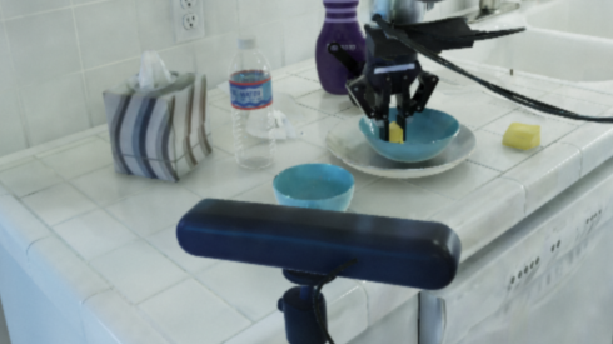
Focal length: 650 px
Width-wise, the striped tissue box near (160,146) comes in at 15.2 cm.
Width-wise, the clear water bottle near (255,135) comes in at 5.9 cm.
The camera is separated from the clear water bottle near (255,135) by 94.6 cm.
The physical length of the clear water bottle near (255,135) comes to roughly 17.7 cm.
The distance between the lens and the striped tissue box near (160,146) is 93.5 cm.
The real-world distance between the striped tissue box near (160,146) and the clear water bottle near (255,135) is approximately 13.7 cm.
